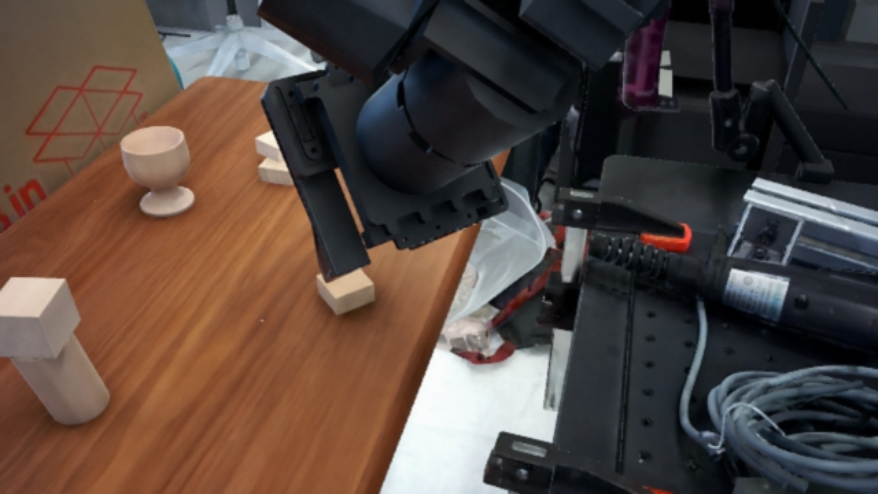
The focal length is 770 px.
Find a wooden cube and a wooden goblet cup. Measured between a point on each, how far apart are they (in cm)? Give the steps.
Wooden cube: at (28, 316), depth ≈ 36.8 cm
Wooden goblet cup: at (163, 147), depth ≈ 60.3 cm
Difference in the image plane ≈ 11.3 cm
Depth difference = 60.3 − 36.8 = 23.5 cm
Distance = √(difference in the image plane² + depth difference²) = √(11.3² + 23.5²) = 26.1 cm
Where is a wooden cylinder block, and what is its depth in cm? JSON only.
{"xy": [67, 375], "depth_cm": 40.2}
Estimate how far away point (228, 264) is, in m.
0.55
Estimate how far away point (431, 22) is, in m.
0.28
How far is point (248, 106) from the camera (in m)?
0.76
